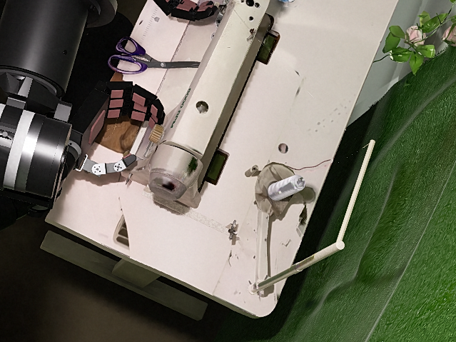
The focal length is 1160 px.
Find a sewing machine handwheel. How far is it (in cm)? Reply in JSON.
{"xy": [169, 184], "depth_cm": 241.7}
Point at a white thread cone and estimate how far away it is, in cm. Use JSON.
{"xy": [285, 191], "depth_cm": 256.9}
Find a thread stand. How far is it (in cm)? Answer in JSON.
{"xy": [277, 169], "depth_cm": 264.8}
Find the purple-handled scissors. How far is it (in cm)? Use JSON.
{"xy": [152, 62], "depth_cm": 267.6}
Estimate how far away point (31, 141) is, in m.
1.772
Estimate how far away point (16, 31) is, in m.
1.817
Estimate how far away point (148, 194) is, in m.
2.609
